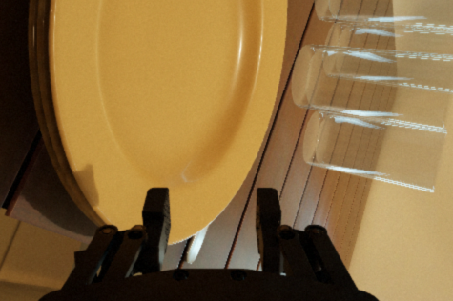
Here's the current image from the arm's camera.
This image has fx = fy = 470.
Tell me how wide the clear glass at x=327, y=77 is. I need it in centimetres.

approximately 6.8 cm

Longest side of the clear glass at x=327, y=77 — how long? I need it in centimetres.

approximately 15.0 cm

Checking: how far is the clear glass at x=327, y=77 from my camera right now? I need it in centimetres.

approximately 46.8 cm

